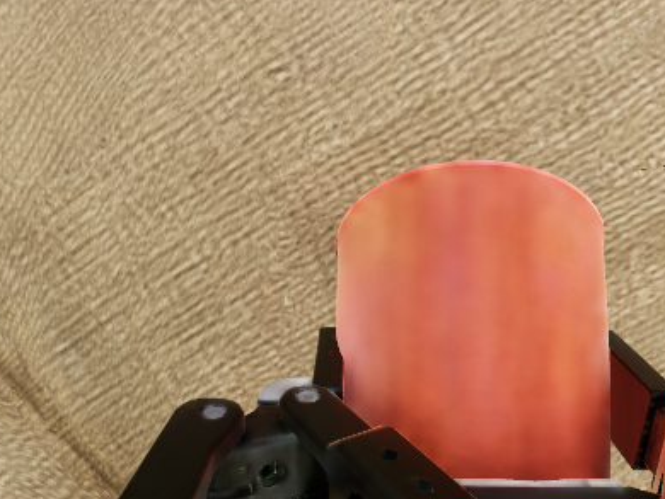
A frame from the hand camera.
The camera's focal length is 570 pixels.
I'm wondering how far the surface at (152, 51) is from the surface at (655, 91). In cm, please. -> approximately 19.0 centimeters
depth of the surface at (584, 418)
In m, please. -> approximately 0.112 meters
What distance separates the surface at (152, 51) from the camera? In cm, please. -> approximately 23.1 centimeters
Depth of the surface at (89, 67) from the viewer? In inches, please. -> approximately 9.3 inches
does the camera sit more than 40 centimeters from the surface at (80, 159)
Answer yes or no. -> no
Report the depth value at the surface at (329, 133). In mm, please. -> approximately 228 millimeters
